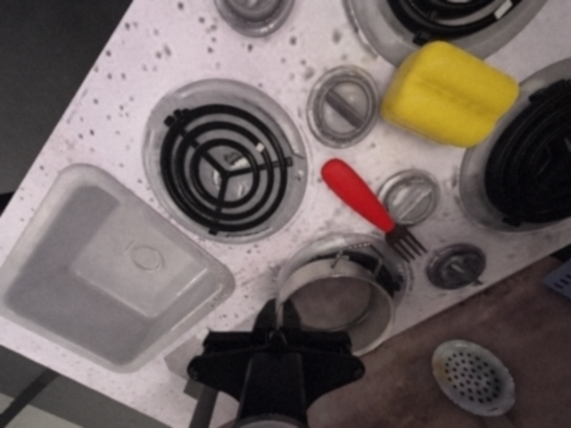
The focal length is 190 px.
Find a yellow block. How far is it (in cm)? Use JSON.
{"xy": [450, 86], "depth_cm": 10.6}
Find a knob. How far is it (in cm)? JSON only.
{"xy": [445, 263], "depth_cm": 18.2}
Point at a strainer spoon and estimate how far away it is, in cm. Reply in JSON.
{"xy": [477, 367], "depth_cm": 15.6}
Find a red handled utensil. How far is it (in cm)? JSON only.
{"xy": [351, 183], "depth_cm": 14.8}
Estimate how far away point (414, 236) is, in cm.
17.1
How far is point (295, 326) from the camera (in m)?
0.125
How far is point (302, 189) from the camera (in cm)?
15.9
